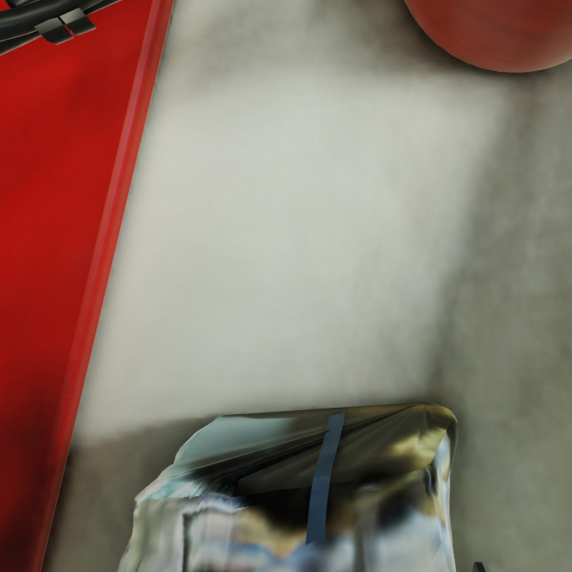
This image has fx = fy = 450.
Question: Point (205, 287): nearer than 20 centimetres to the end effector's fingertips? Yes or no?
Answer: Yes.

